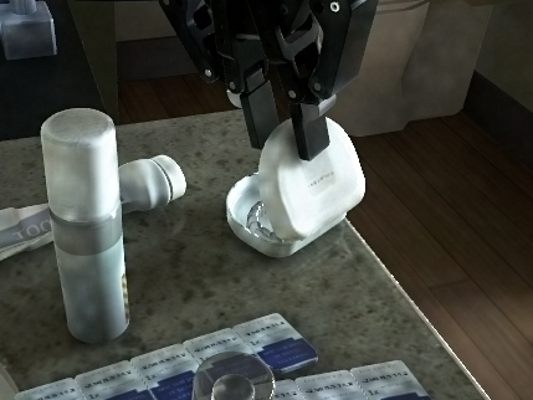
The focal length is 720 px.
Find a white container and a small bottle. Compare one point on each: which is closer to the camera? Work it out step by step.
White container: at (296, 186), depth ≈ 41.9 cm
Small bottle: at (95, 307), depth ≈ 36.8 cm
Compare the depths: 36.8 < 41.9
Closer to the camera: small bottle
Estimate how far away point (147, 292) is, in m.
0.42
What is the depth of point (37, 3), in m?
0.93
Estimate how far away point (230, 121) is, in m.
0.57
